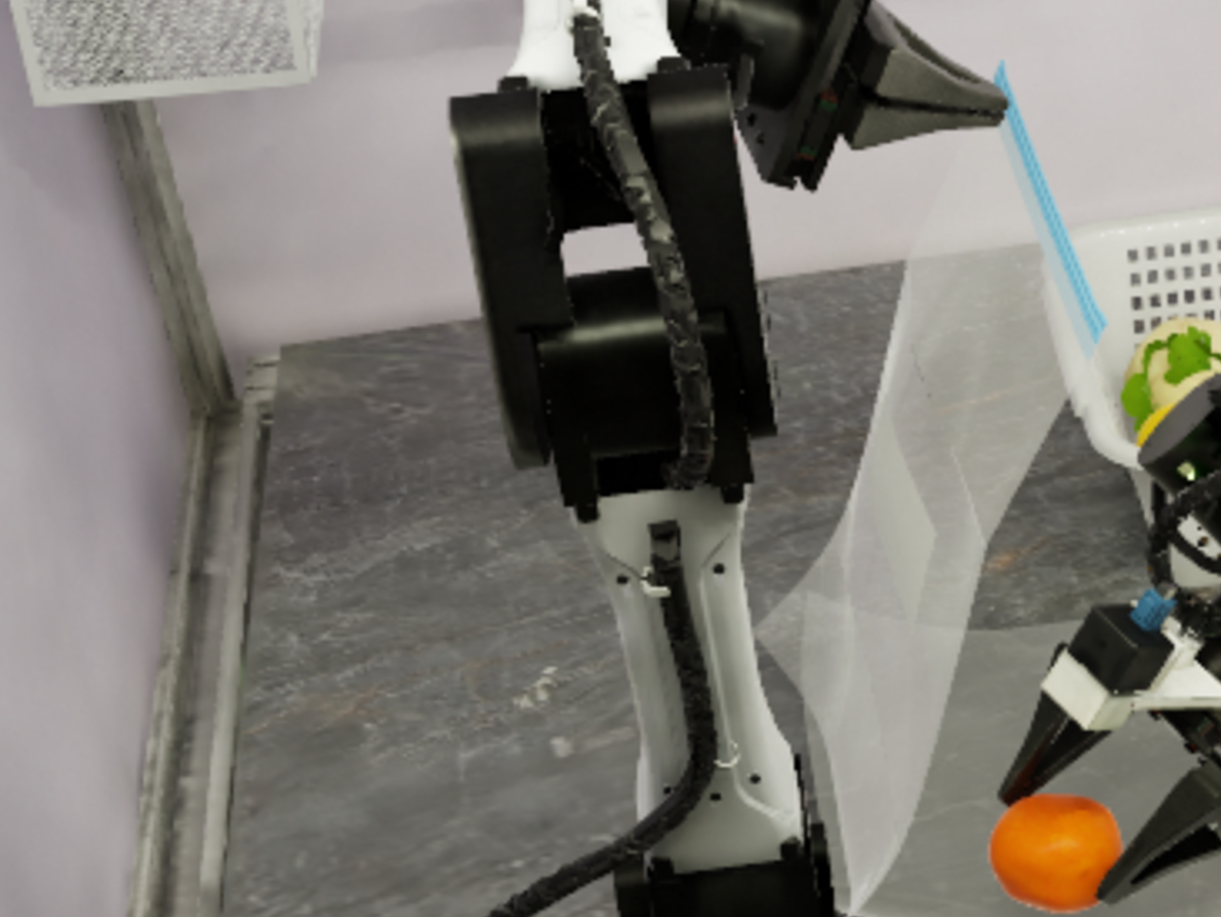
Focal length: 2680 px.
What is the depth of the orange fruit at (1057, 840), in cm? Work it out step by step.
Real size: about 5.5 cm
Edge pixels: (1027, 905), (1078, 797)
Size in pixels = sqrt((1078 - 1027)^2 + (905 - 797)^2) = 119 px
Depth = focal length * real size / size in pixels = 2680 * 5.5 / 119 = 123.9 cm
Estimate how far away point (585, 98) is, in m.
0.855
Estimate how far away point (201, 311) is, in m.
1.711
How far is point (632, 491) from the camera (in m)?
0.925
